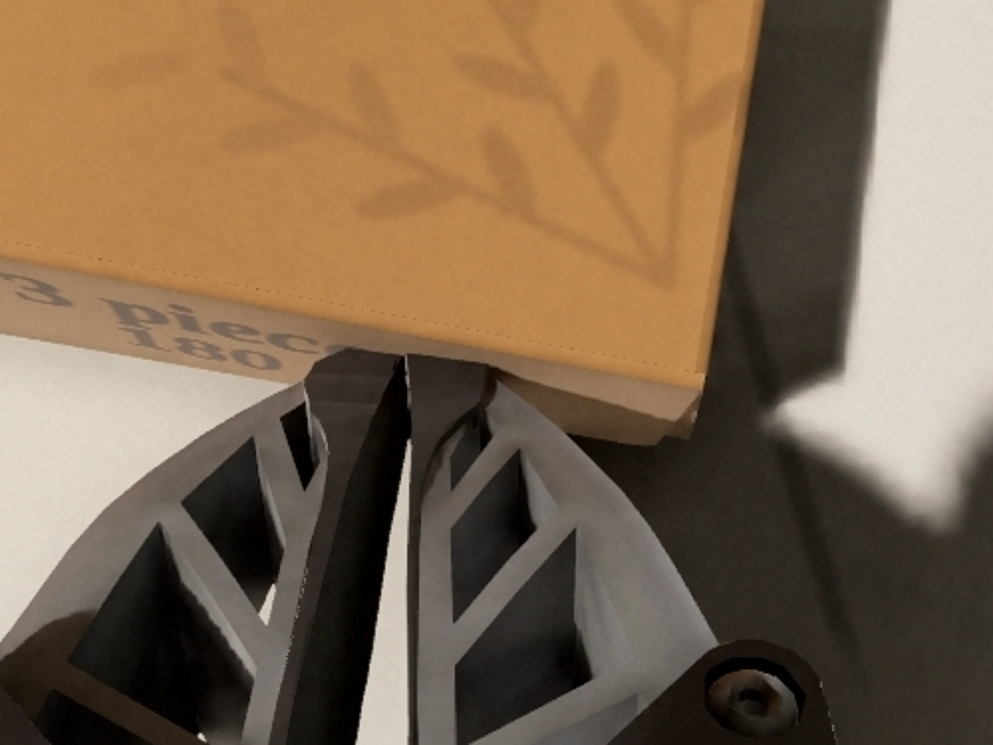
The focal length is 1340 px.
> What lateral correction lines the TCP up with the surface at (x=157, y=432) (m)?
0.035 metres left
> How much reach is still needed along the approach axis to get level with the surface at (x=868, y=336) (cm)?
3.0 centimetres
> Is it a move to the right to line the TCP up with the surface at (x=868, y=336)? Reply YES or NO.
YES
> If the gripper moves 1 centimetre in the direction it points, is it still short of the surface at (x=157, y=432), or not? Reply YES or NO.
YES
